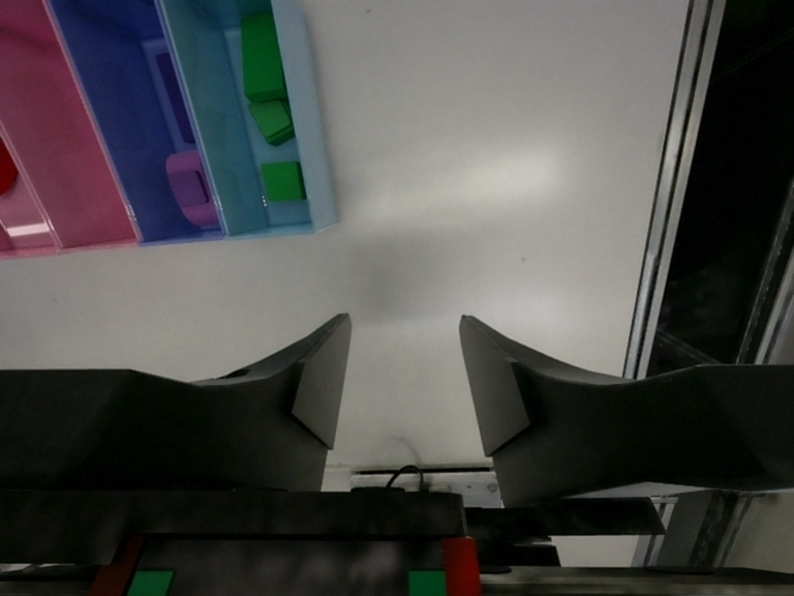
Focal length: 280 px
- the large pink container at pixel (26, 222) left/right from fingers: left by 40.5 centimetres
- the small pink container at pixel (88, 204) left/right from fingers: left by 28.8 centimetres
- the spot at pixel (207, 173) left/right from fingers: left by 14.6 centimetres
